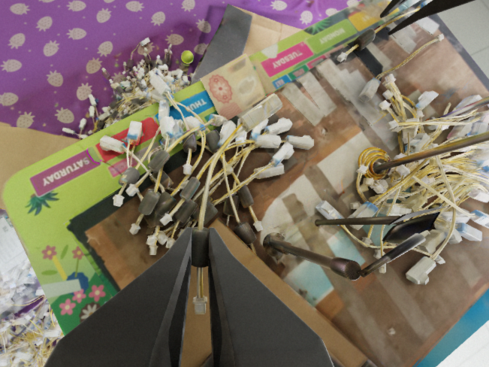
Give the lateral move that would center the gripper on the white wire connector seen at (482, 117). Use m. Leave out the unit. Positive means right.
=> +0.290
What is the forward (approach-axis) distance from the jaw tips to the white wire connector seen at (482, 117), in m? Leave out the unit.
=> 0.126
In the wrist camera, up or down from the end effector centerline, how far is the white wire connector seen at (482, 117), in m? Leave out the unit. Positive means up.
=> +0.039
